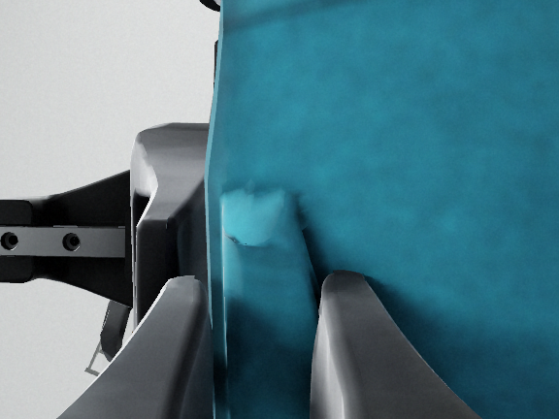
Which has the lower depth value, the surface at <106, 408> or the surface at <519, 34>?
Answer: surface at <106, 408>
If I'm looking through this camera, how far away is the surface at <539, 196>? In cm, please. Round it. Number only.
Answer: 11
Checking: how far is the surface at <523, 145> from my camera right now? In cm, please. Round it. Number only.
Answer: 11
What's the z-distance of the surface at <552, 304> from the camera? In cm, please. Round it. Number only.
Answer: 11
